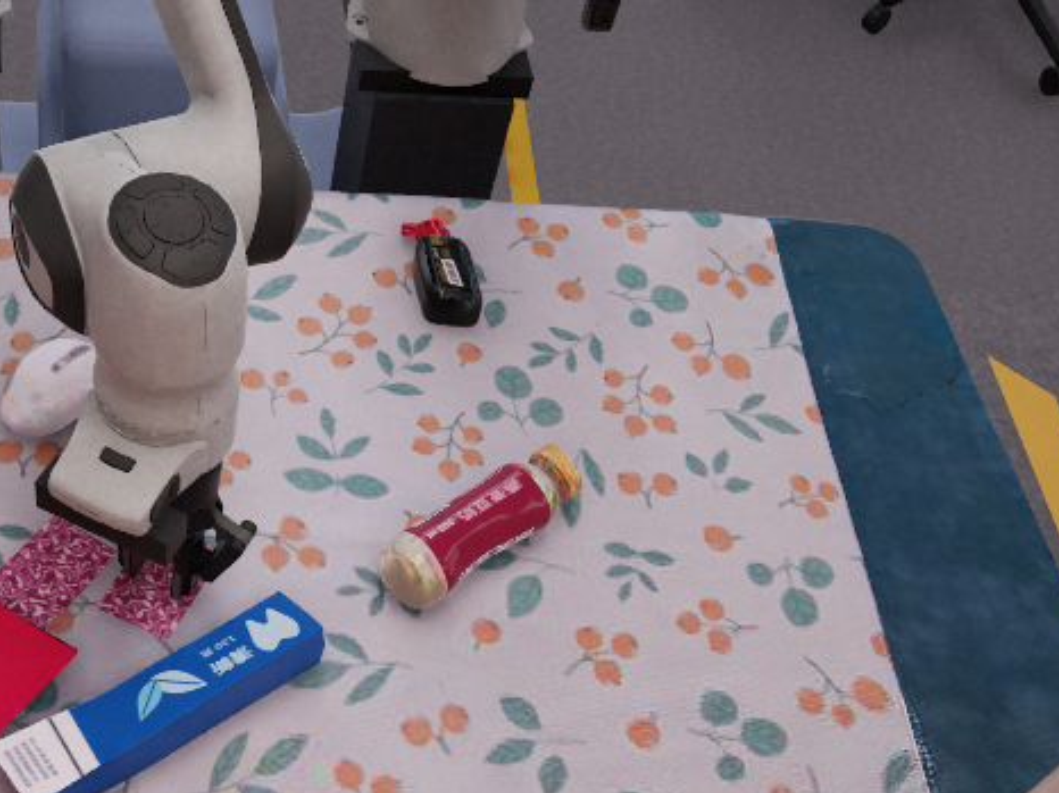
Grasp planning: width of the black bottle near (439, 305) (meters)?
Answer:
The physical width of the black bottle near (439, 305) comes out to 0.05 m.
